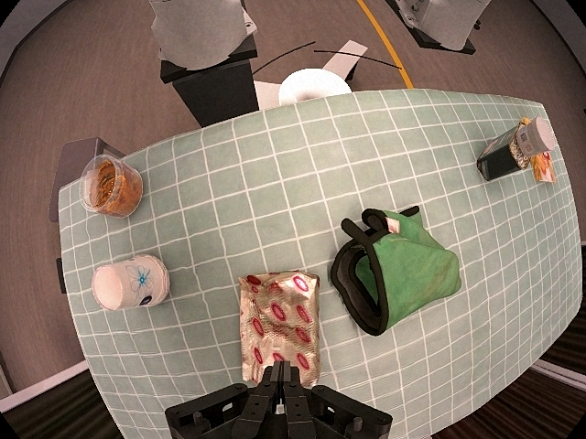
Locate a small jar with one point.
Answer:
(526, 148)

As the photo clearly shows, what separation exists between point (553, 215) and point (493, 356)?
0.35 m

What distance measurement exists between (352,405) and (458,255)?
30.5 cm

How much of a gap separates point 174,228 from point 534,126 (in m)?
0.53

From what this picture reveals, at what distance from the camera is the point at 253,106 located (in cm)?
48.0

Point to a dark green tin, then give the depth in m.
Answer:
(493,168), 0.294 m

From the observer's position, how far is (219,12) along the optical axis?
245 mm

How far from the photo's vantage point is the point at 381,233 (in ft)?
0.76

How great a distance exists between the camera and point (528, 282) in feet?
1.00

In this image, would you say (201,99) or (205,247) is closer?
(205,247)

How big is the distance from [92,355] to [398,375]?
0.52 metres

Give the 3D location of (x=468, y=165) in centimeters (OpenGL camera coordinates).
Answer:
(29.5, 9.0, -32.6)

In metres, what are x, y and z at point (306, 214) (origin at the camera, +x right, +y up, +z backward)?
(0.017, 0.007, -0.312)

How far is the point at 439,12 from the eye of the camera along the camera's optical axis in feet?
0.92

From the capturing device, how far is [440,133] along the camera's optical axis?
0.33 meters

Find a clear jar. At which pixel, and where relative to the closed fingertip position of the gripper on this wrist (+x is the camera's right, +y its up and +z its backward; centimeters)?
(125, 199), offset (-21.9, 15.3, -10.5)

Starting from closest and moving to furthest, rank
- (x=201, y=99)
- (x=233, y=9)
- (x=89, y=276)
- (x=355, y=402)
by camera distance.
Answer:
(x=355, y=402) → (x=233, y=9) → (x=89, y=276) → (x=201, y=99)

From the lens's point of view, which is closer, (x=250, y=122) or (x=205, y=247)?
(x=205, y=247)

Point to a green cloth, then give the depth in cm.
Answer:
(370, 271), 30.1 cm

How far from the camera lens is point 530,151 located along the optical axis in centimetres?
22.3

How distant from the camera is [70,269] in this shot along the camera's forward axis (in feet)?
0.97
